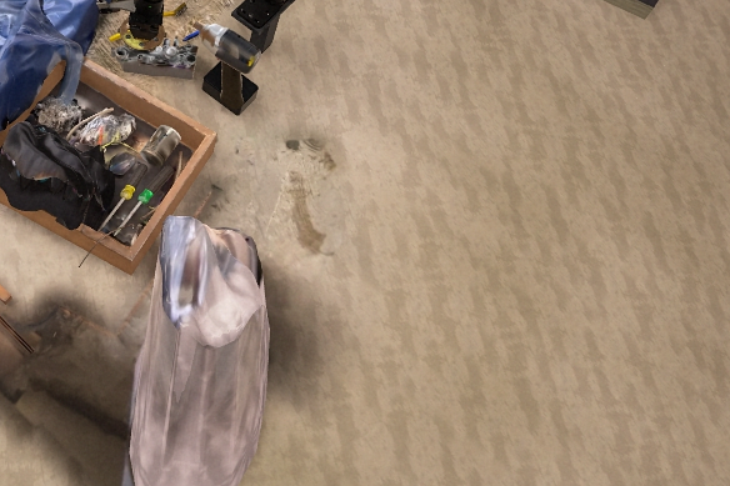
**Question:** What's the depth to the plastic bag at (191, 299)?
**Answer:** 1.58 m

**Question:** What's the depth to the black bag at (68, 175)?
**Answer:** 1.63 m

**Question:** Does the width of the black bag at (68, 175) exceed 0.4 m?
**Answer:** no

